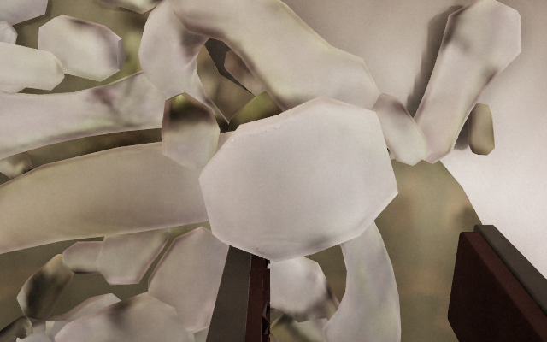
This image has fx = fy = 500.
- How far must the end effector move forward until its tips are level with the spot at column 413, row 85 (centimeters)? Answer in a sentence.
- Looking down the gripper's axis, the fingertips are behind the spot at column 413, row 85 by 3.8 cm.
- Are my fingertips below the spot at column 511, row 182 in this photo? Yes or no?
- Yes.
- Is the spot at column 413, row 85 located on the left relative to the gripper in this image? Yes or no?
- no
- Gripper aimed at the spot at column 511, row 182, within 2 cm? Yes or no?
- no
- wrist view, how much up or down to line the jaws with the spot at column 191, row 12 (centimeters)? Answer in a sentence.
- In the eye-in-hand camera, the up/down gap between the gripper's aim and the spot at column 191, row 12 is 4.7 cm up.
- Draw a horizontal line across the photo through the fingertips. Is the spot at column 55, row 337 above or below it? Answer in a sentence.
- The spot at column 55, row 337 appears below the fingertips in the photo.
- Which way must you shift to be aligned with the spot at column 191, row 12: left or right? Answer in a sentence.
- Aligning the TCP with the spot at column 191, row 12 requires a shift to the left.
